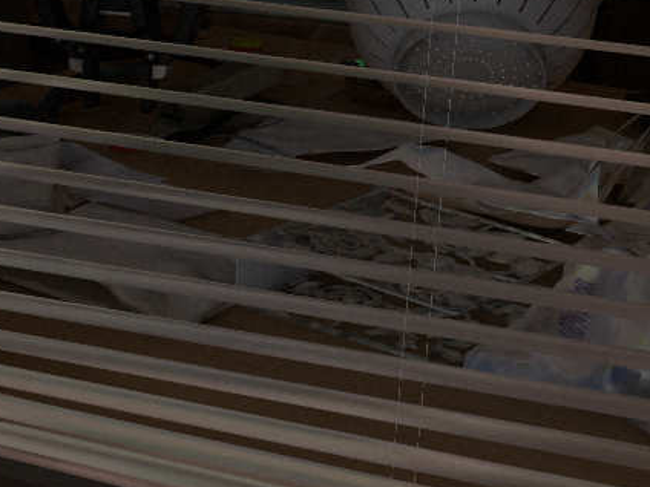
Question: How far away does the surface at <166, 104> sit from the point where this was shot in metres?
Answer: 1.296 meters.

Question: I want to know how far the surface at <630, 230> is from the camera. Use metres.
Answer: 1.050 meters.

Question: Distance, the surface at <26, 328> to the surface at <537, 423> in metres?
Answer: 0.289 meters.

